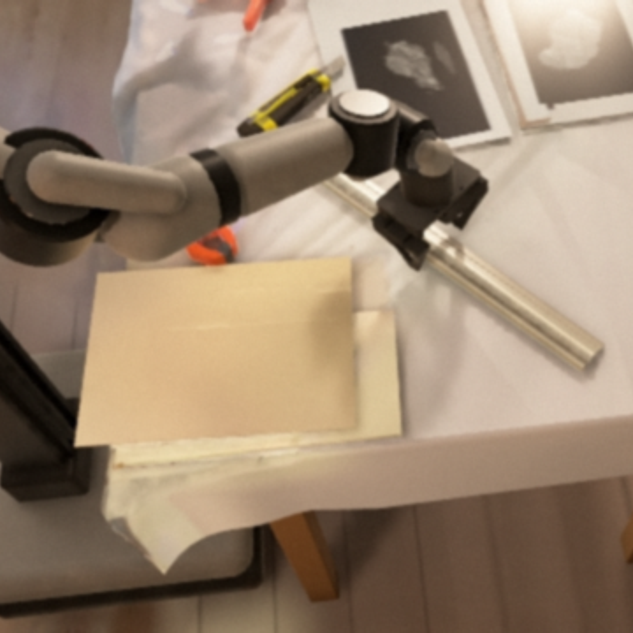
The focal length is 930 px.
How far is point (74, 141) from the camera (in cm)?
67.5
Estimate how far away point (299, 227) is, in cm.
109.5
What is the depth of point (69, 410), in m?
1.600
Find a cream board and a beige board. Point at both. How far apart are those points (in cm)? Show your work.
Cream board: pixel (382, 421), depth ≈ 96.0 cm
Beige board: pixel (217, 343), depth ≈ 100.4 cm
Difference across the image ≈ 19.7 cm
Depth difference = 100.4 - 96.0 = 4.4 cm
Total distance = √(difference across the image² + depth difference²) = √(19.7² + 4.4²) = 20.2 cm
